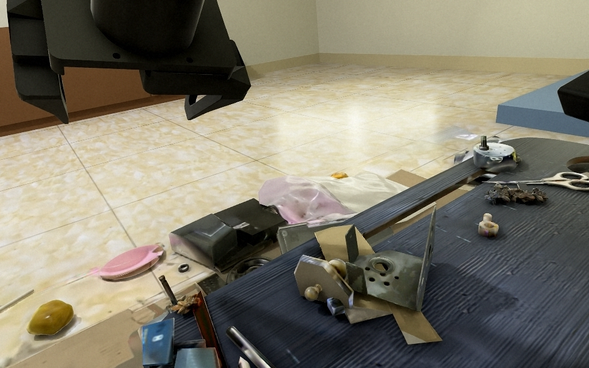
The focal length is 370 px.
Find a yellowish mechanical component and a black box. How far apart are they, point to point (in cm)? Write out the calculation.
Yellowish mechanical component: at (318, 287), depth ≈ 26.3 cm
Black box: at (211, 247), depth ≈ 72.0 cm
Difference in the image plane ≈ 18.7 cm
Depth difference = 72.0 - 26.3 = 45.7 cm
Distance = √(difference in the image plane² + depth difference²) = √(18.7² + 45.7²) = 49.4 cm
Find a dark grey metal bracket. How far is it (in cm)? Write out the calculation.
Location: (410, 273)
Edges: (348, 254), (431, 259)
Span in pixels = √((431 - 348)² + (259 - 254)²) = 83 px
Actual span ≈ 6.3 cm
Depth = focal length · actual span / span in pixels = 370 · 6.3 / 83 = 28.1 cm
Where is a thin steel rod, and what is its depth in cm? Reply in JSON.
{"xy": [248, 347], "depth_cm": 23.3}
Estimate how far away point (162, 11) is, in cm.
18.2
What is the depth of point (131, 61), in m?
0.202
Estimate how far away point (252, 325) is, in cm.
26.0
